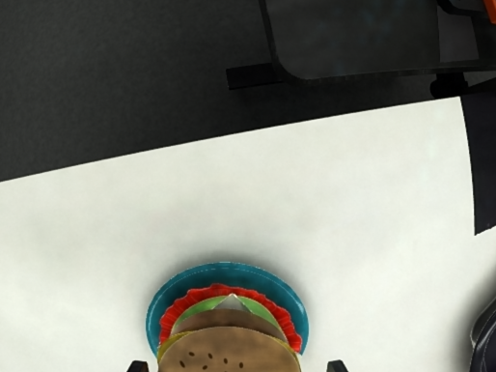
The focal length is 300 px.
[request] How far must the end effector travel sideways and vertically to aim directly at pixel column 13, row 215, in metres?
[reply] left 0.157, up 0.065
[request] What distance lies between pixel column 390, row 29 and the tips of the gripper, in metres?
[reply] 0.222
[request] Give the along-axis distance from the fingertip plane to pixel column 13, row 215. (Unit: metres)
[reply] 0.039
